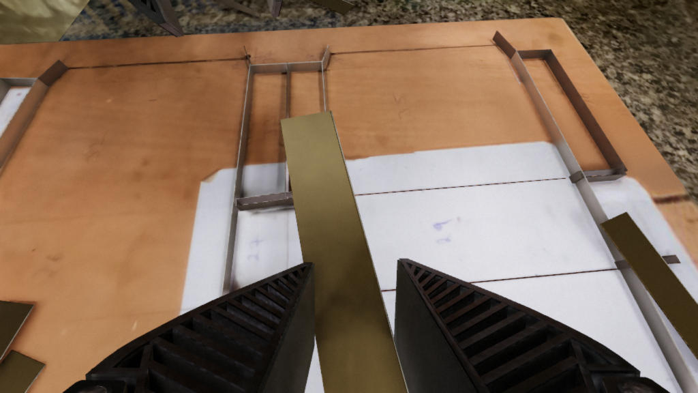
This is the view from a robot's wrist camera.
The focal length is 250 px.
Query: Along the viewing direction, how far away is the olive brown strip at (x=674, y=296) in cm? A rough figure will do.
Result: 15 cm
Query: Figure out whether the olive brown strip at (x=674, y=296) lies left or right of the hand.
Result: right
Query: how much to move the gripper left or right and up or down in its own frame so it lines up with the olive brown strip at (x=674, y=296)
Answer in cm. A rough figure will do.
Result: right: 19 cm, down: 3 cm
